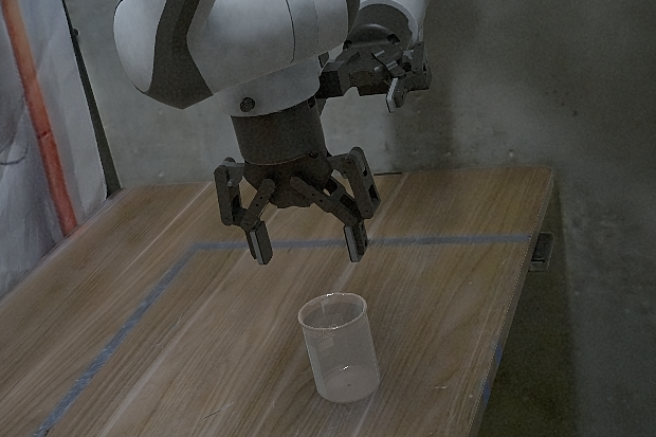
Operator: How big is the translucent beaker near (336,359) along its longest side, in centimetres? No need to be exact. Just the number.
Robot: 12
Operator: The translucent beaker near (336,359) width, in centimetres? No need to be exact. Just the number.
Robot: 7
